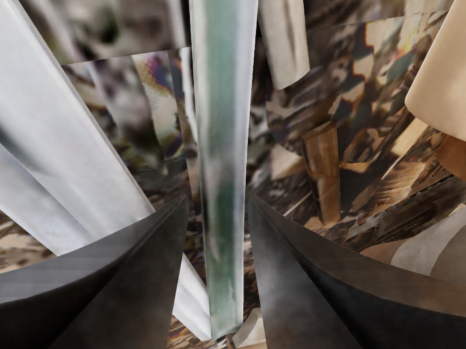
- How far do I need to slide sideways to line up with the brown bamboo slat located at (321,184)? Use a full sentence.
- To line the gripper up with the brown bamboo slat located at (321,184), it needs to move 0.081 m right.
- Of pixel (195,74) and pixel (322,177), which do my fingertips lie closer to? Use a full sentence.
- When pixel (195,74) and pixel (322,177) are compared by distance to the fingertips, the closer is pixel (195,74).
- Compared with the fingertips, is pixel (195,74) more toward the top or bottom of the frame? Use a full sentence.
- Pixel (195,74) is closer to the top edge than the fingertips.
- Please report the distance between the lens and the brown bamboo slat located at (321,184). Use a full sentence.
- Along the camera's viewing axis, the brown bamboo slat located at (321,184) is 0.187 m out.
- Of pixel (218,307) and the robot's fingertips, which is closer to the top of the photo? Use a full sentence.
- The robot's fingertips are nearer the top of the photo than pixel (218,307).
